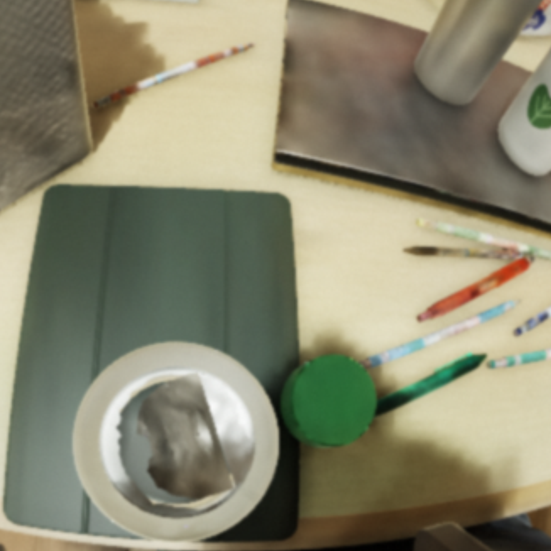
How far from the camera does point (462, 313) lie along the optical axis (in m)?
0.370

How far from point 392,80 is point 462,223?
6.00 inches

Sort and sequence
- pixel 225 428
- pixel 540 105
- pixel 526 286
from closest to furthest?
pixel 225 428
pixel 540 105
pixel 526 286

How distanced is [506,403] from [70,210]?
38.4 centimetres

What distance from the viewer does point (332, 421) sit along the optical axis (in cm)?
28.3

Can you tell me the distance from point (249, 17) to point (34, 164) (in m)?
0.294

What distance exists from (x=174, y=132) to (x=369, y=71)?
20.1cm

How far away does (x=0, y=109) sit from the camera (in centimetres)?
23.2

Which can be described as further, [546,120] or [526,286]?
[526,286]

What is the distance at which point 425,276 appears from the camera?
1.227 feet

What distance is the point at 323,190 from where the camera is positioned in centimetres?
38.3

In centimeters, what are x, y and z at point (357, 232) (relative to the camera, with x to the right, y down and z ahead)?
(6.8, -3.4, 37.5)

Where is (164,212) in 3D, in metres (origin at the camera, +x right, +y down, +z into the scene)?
(-0.081, -0.047, 0.332)

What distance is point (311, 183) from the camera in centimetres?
38.3

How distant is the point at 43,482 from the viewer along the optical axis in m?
0.248

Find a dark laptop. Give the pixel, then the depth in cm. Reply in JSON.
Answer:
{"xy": [362, 122], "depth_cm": 39.1}

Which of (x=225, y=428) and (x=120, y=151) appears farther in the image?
(x=120, y=151)

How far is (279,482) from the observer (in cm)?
28.2
